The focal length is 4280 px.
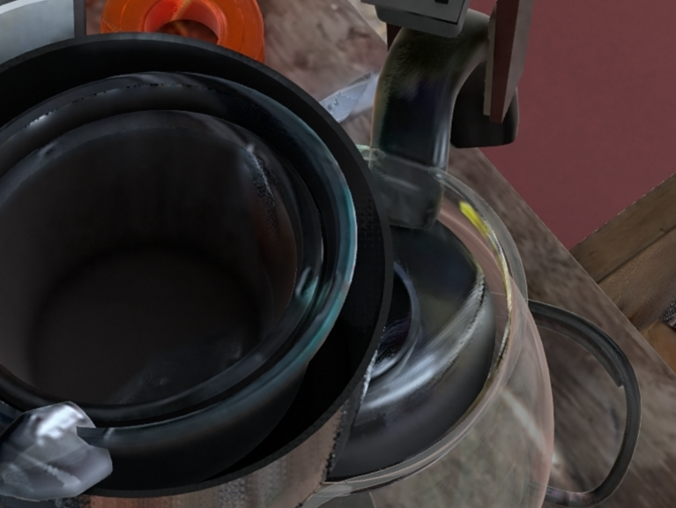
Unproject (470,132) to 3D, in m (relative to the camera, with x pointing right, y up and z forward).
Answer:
(0.039, 0.036, 1.263)

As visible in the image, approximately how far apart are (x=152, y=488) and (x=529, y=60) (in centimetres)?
95.1

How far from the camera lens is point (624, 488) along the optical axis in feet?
4.34

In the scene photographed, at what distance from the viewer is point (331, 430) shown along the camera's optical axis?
106.7cm

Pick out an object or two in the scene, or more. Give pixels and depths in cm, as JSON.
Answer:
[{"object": "black filter basket", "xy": [130, 314], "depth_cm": 112.8}]

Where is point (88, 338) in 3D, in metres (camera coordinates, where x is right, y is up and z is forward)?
(-0.066, -0.022, 1.125)

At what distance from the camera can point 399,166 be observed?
117.8 centimetres

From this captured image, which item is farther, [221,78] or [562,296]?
[562,296]

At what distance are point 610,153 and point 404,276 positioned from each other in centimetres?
85.1

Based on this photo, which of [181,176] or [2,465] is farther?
[181,176]

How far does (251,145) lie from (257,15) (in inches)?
11.55

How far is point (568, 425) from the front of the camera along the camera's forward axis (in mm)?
1333

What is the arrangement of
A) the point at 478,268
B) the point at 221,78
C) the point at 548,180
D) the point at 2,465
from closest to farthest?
the point at 2,465 < the point at 221,78 < the point at 478,268 < the point at 548,180

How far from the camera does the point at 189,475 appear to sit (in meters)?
1.10

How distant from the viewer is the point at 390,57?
3.903 ft

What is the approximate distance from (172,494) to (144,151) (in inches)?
4.01

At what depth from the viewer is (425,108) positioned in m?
1.18

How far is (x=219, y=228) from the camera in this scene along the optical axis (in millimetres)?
1122
